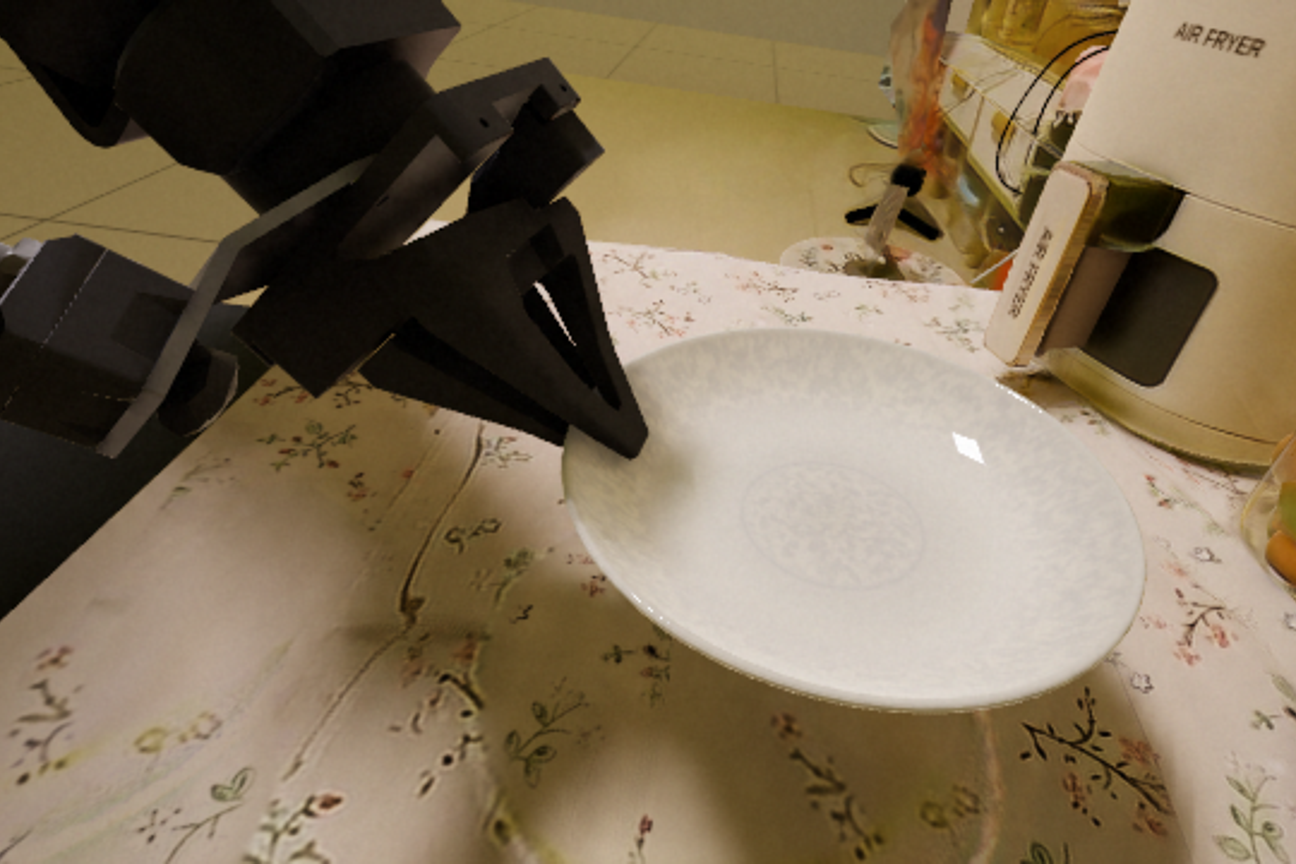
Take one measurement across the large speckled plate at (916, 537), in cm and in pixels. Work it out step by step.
Real span ≈ 16.3 cm
Edges: (566, 438), (1142, 602)
Apparent span = √((1142 - 566)² + (602 - 438)²) = 599 px
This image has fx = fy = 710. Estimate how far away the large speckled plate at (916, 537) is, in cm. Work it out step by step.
Depth = focal length × real span / apparent span = 710 × 16.3 / 599 = 19.3 cm
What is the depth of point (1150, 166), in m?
0.38
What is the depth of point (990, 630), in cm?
19.4
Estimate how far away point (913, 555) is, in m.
0.22
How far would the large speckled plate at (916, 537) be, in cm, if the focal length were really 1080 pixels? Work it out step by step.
Depth = focal length × real span / apparent span = 1080 × 16.3 / 599 = 29.4 cm
